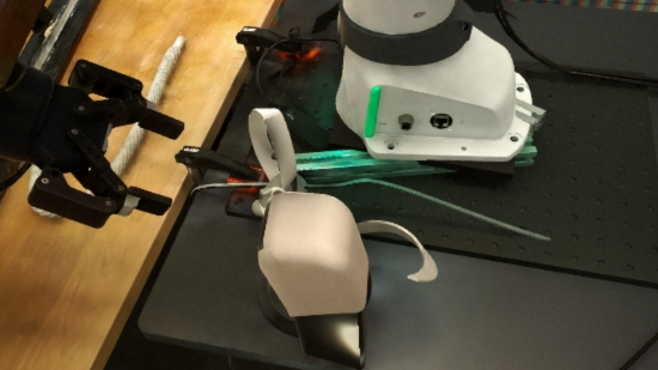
nearest to cam (the white curved band at (284, 158)|the headset at (321, 268)) ... headset
extra depth of the rope at (168, 58) over point (339, 177) (cm) ... 16.2
point (175, 244) depth estimate (cm) ... 62.7
point (424, 149) camera depth (cm) ... 62.5
distance between the headset at (321, 268) and the rope at (168, 58) (cm) ... 54.0
estimated depth of point (553, 351) (cm) ... 52.9
